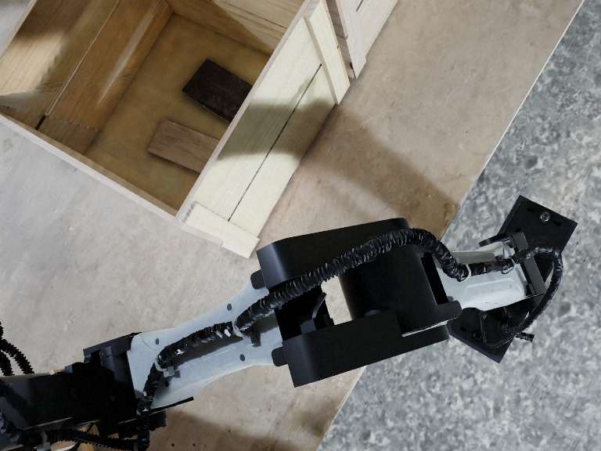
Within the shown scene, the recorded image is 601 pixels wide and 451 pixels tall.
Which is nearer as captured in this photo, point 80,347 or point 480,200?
point 80,347

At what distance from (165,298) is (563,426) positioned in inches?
42.71

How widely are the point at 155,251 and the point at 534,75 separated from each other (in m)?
0.609

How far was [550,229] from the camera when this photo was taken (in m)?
0.694

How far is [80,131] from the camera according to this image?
2.790ft

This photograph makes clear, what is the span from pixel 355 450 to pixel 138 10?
1.198 m

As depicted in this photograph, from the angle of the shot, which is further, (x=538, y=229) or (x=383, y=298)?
(x=538, y=229)

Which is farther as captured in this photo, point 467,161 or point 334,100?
point 334,100

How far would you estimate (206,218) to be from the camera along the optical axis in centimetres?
60.6

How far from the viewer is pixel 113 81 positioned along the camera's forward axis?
0.859m

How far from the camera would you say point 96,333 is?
2.690 feet

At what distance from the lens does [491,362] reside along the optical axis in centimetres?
140.8

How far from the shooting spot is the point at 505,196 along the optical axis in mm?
1472

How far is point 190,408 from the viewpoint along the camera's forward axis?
2.510 ft

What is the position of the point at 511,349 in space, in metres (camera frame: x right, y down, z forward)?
(0.551, 0.324, 1.401)

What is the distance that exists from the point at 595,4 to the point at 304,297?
1.559m

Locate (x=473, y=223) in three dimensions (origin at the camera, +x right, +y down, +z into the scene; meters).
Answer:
(0.478, -0.005, 1.481)
